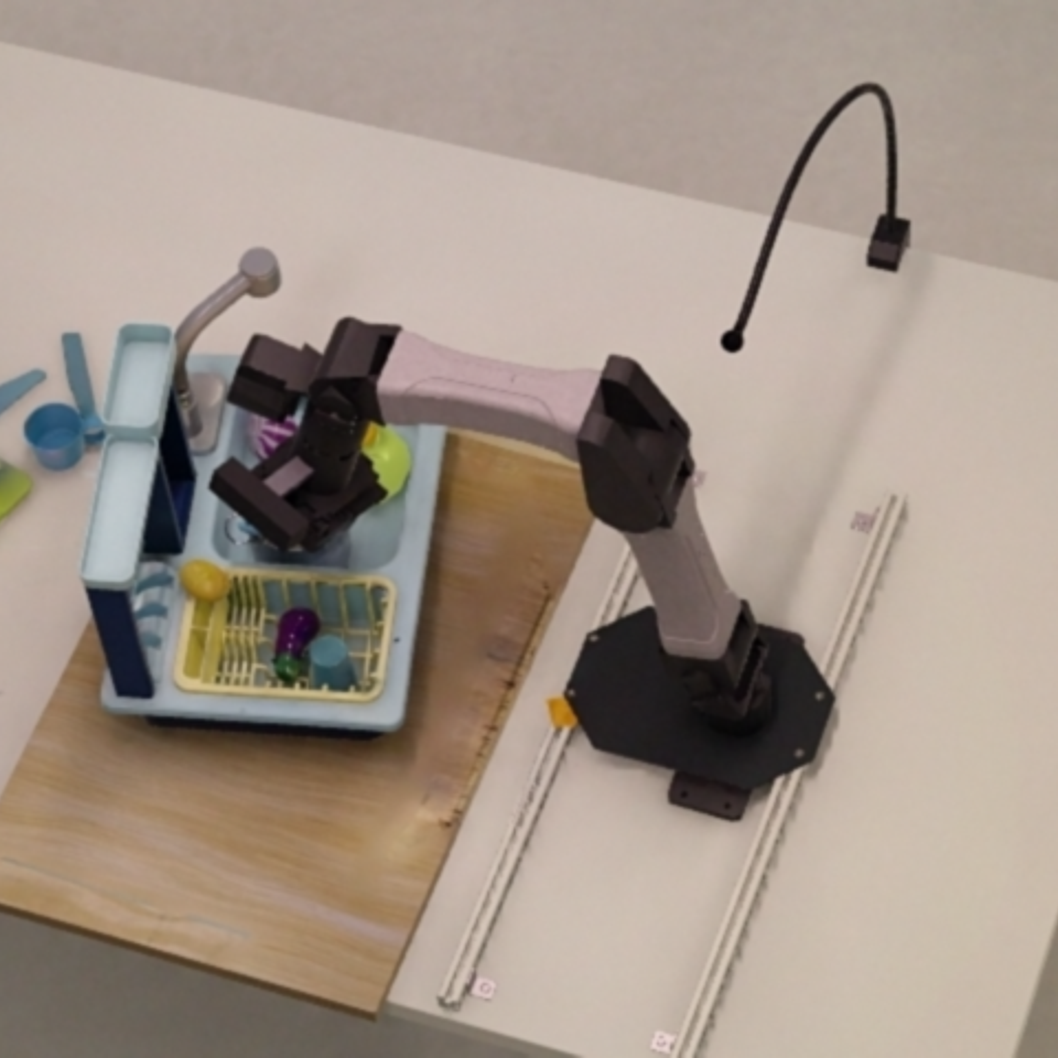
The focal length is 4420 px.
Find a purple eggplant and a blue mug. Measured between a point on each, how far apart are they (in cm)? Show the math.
Purple eggplant: pixel (287, 666), depth ≈ 393.6 cm
Blue mug: pixel (62, 435), depth ≈ 420.1 cm
Offset across the image ≈ 30.1 cm
Depth offset = 420.1 - 393.6 = 26.5 cm
Total distance = √(offset across the image² + depth offset²) = √(30.1² + 26.5²) = 40.1 cm
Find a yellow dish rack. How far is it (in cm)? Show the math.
Pixel: (210, 627)
Edges: (181, 628), (389, 641)
Apparent span = √((389 - 181)² + (641 - 628)²) = 208 px
Real span ≈ 18.7 cm
Distance = focal length × real span / apparent span = 4420 × 18.7 / 208 = 397.4 cm
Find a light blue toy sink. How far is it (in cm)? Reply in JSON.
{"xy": [137, 470], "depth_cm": 381.8}
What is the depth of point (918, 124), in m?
5.24
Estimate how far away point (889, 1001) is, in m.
3.78
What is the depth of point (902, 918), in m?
3.82
